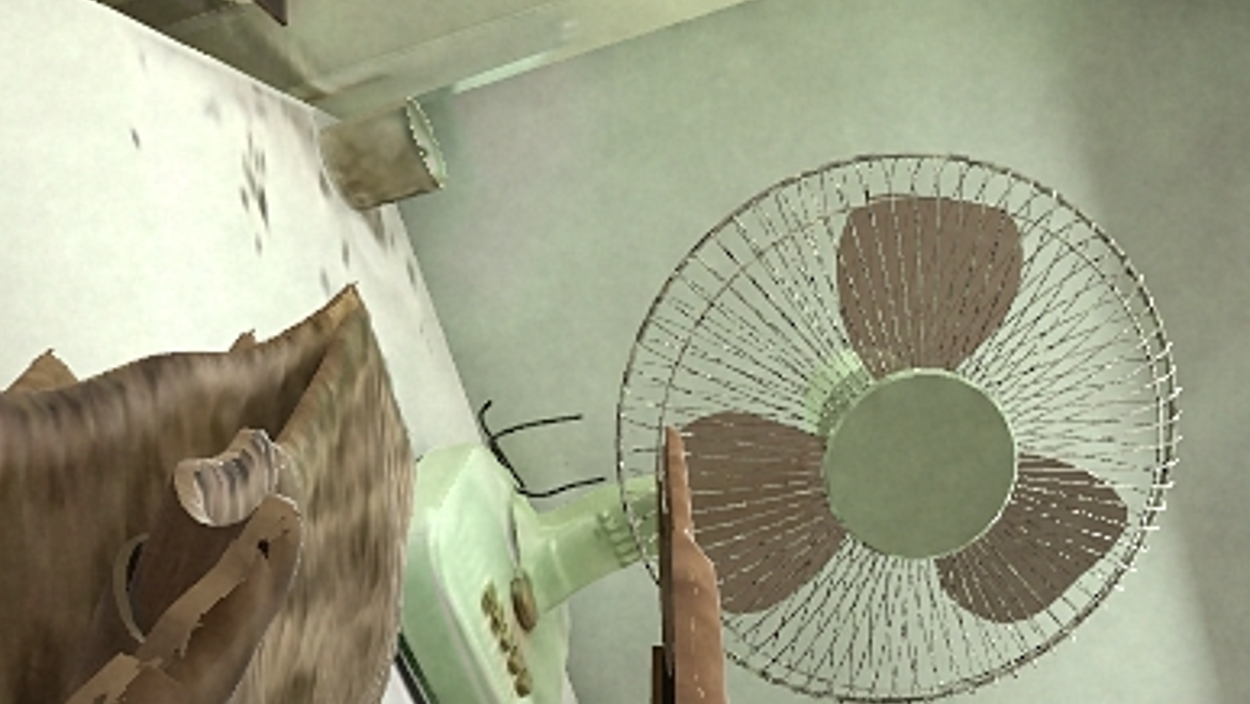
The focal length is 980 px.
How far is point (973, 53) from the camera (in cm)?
103.6
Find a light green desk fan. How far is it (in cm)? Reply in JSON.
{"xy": [906, 431], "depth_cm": 68.1}
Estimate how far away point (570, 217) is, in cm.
104.2
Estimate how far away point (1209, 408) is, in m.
1.109
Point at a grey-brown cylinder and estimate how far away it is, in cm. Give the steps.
Location: (379, 140)
Edges: (366, 113), (396, 202)
Span in the image = √((396 - 366)² + (202 - 113)²) = 94 px
Actual span ≈ 7.7 cm
Distance = focal length × actual span / span in the image = 980 × 7.7 / 94 = 80.3 cm
